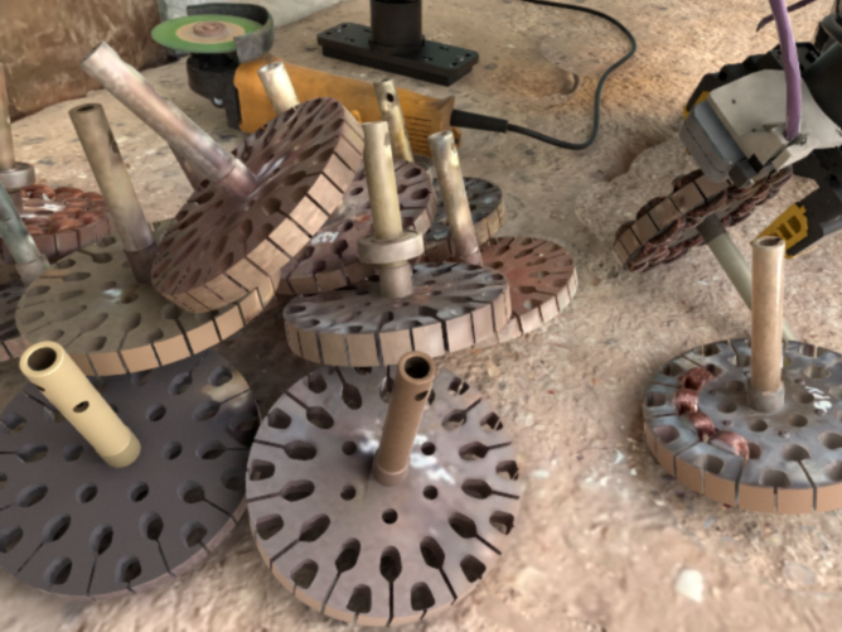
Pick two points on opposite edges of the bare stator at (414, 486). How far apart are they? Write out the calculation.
True span: about 14.0 cm
Endpoints: (247, 507), (520, 473)
Span in pixels = sqrt((520 - 247)^2 + (507 - 473)^2) = 275 px
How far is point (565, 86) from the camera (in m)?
0.864
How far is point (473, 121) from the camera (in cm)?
66.7
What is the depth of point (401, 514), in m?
0.346
